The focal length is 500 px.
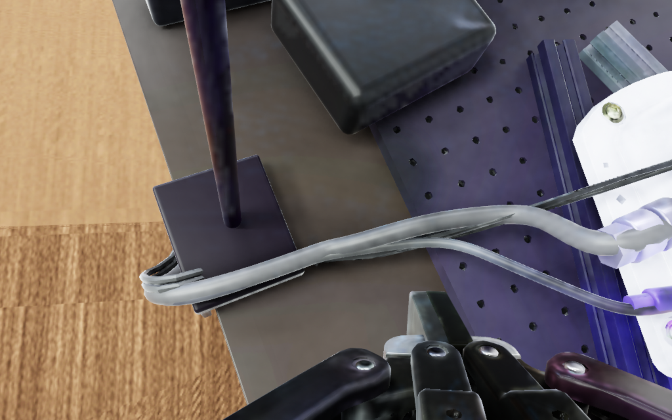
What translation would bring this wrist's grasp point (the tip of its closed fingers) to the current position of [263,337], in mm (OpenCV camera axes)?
(-73, 40, 133)

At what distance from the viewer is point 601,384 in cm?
10.9

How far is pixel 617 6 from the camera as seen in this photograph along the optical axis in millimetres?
409

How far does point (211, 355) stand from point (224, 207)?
2.753 ft

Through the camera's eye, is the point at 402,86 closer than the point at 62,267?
Yes

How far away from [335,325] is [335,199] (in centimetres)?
8.2

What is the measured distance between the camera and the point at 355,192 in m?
0.338

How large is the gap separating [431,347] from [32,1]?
141.4 centimetres

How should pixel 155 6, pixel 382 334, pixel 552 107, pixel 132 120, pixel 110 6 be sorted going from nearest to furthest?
pixel 382 334 → pixel 155 6 → pixel 552 107 → pixel 132 120 → pixel 110 6

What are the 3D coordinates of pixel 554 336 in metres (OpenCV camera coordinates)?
(0.137, 0.080, 0.314)

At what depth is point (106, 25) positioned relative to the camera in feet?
3.971

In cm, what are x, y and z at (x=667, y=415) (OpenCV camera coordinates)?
(6.6, 4.1, 9.9)

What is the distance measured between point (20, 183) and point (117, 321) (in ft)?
1.203

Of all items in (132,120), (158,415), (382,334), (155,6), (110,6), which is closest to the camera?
(382,334)

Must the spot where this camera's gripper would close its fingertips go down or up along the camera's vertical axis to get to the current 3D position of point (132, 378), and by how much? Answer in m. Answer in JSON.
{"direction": "down", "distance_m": 0.297}

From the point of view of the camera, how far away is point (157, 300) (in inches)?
11.31

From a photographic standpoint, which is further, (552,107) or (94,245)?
(94,245)

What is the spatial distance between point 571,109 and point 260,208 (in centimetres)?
21.9

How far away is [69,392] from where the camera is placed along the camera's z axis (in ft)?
3.162

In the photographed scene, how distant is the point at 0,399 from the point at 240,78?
36.62 inches

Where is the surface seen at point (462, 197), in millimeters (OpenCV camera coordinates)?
(85, -9, 335)

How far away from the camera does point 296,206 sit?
1.080 feet

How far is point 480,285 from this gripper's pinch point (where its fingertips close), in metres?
0.163

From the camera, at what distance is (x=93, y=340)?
99.8 cm

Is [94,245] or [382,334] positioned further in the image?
[94,245]

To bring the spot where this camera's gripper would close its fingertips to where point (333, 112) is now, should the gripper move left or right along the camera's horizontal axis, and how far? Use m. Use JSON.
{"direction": "left", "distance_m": 0.032}

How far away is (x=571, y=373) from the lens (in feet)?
0.371
